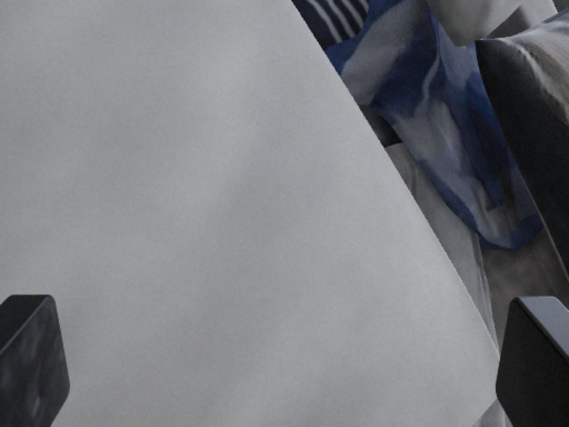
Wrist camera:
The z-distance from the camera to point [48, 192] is 23.7 cm.
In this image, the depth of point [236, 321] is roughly 27.2 cm.
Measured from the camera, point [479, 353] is 37.8 cm away.
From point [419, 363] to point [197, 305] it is 16.0 cm.
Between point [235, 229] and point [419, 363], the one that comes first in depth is point [235, 229].
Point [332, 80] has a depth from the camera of 35.5 cm.
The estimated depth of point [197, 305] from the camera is 26.2 cm.
